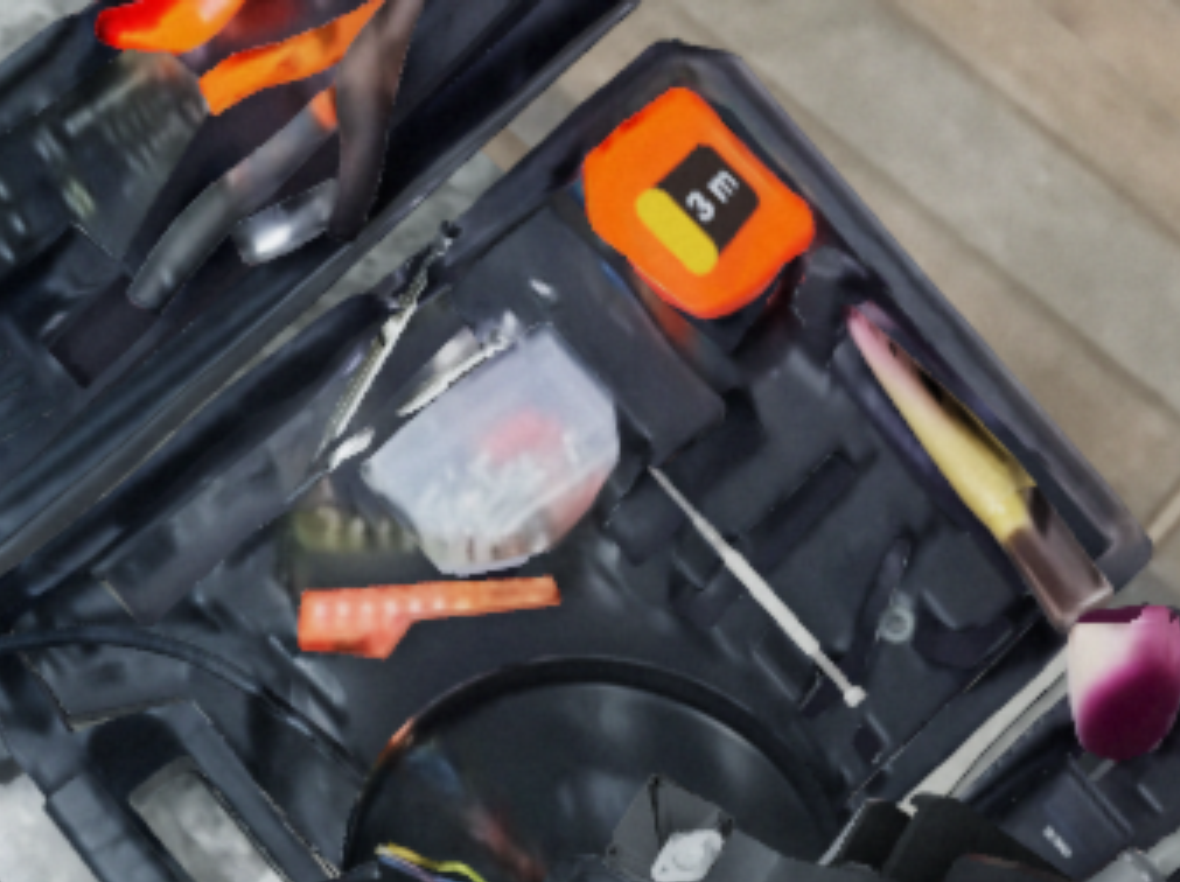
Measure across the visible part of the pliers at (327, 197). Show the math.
Actual span: about 4.3 cm
Edges: (267, 140), (360, 229)
Span in the image = sqrt((360 - 267)^2 + (229 - 140)^2) = 129 px
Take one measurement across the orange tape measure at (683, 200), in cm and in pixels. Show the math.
Actual span: about 7.4 cm
Edges: (613, 130), (769, 286)
Span in the image = sqrt((769 - 613)^2 + (286 - 130)^2) = 221 px
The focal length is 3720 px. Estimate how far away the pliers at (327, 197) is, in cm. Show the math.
Depth = focal length * actual span / span in the image = 3720 * 4.3 / 129 = 124.0 cm
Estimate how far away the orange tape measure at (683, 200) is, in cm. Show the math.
Depth = focal length * actual span / span in the image = 3720 * 7.4 / 221 = 124.6 cm
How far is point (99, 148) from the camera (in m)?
1.21
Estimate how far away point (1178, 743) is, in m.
1.20
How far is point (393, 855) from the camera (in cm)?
112.5
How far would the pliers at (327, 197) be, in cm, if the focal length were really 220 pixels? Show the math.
Depth = focal length * actual span / span in the image = 220 * 4.3 / 129 = 7.3 cm
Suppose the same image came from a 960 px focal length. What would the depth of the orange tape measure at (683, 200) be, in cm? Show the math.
Depth = focal length * actual span / span in the image = 960 * 7.4 / 221 = 32.1 cm
